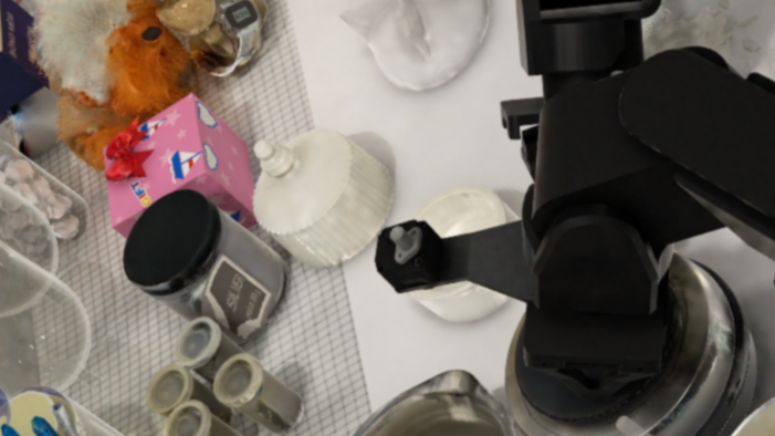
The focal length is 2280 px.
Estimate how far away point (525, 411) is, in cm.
121.2
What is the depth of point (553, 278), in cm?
103.4
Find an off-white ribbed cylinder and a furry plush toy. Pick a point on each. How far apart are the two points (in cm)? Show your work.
Off-white ribbed cylinder: pixel (331, 200), depth ≈ 141.5 cm
Furry plush toy: pixel (91, 31), depth ≈ 154.1 cm
Gap across the image ≈ 20.2 cm
Depth gap = 154.1 − 141.5 = 12.6 cm
Straight-line distance = √(gap across the image² + depth gap²) = √(20.2² + 12.6²) = 23.8 cm
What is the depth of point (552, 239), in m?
1.009
